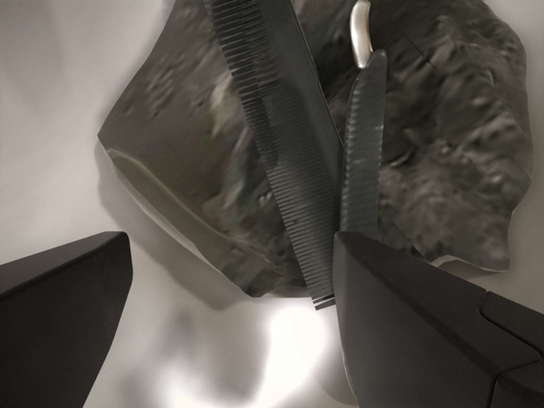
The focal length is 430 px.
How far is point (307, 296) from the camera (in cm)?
18.4
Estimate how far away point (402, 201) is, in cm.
15.8
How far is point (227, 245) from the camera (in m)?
0.158
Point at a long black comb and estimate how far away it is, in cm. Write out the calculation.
Pixel: (289, 114)
Endpoints: (260, 154), (336, 126)
Span in pixels = √((336 − 260)² + (154 − 126)²) = 81 px
Physical span ≈ 3.0 cm
Depth = focal length × physical span ÷ span in pixels = 430 × 3.0 ÷ 81 = 15.9 cm
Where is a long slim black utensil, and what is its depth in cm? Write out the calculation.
Pixel: (368, 162)
Endpoints: (346, 118), (383, 120)
Span in pixels = √((383 − 346)² + (120 − 118)²) = 37 px
Physical span ≈ 1.4 cm
Depth = focal length × physical span ÷ span in pixels = 430 × 1.4 ÷ 37 = 16.3 cm
